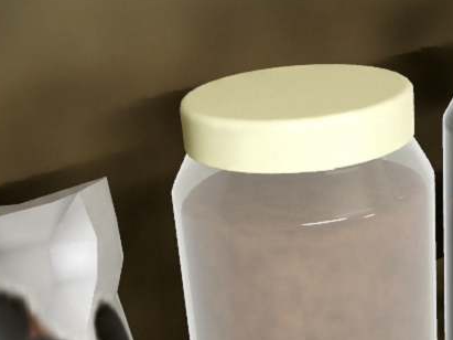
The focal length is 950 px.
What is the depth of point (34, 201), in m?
0.224
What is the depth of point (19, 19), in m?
0.330
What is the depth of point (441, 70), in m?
0.453
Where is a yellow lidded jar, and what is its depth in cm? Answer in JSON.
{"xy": [257, 195], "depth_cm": 24.8}
